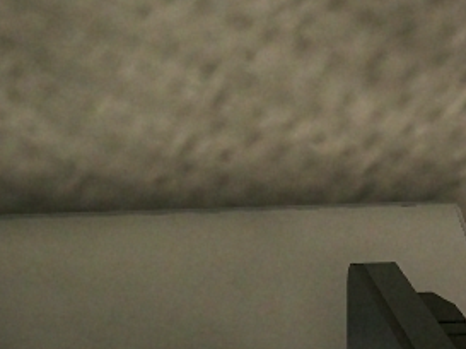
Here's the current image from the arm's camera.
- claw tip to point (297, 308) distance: 1.5 inches
